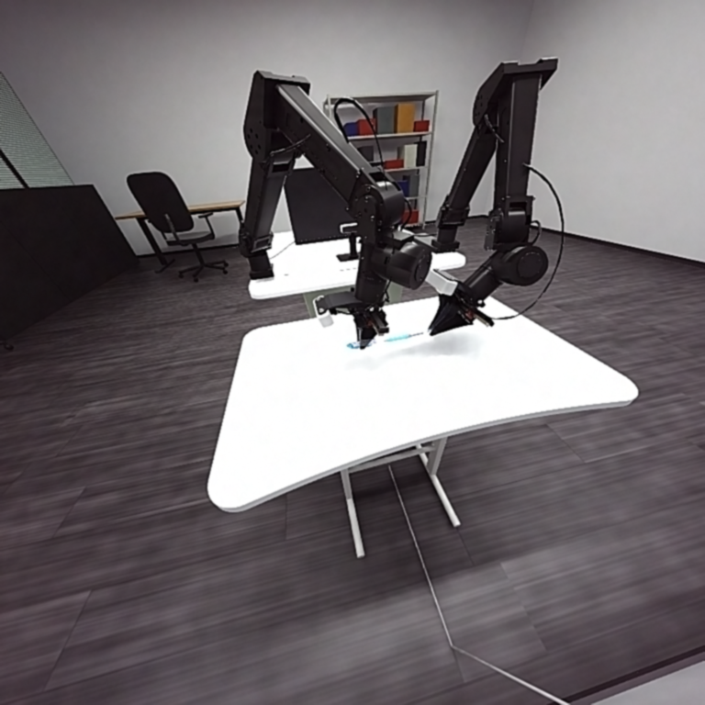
Of the spot at pixel (321, 132) and the spot at pixel (597, 654), the one sitting further away is the spot at pixel (597, 654).
Given the spot at pixel (217, 356) and the spot at pixel (416, 411), the farther one from the lens is the spot at pixel (217, 356).
Between the spot at pixel (256, 473) and the spot at pixel (480, 91), the one that lies farther from the camera is the spot at pixel (480, 91).
The z-distance from the camera to the spot at pixel (231, 422) is 41.1cm.
Measured in 3D, the distance from the spot at pixel (321, 132) to the spot at pixel (217, 356) is 169.9cm.
From the spot at pixel (480, 91) to the spot at pixel (256, 473) it is 78.8cm.
